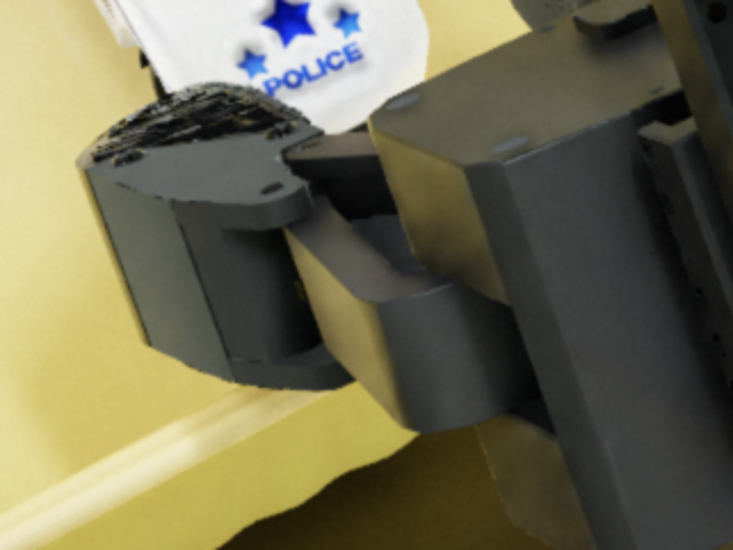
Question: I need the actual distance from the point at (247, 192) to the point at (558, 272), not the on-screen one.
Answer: 0.080 m.

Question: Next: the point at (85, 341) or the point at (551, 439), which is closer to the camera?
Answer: The point at (551, 439).

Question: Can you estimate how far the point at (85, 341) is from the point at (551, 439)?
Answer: 0.190 m.

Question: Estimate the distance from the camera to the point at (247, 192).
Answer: 0.757 m.

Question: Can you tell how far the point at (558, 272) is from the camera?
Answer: 0.687 m.

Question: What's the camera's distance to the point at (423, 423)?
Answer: 0.715 m.

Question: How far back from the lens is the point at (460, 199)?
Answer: 0.693 m.

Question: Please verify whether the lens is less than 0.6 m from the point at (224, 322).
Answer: No.

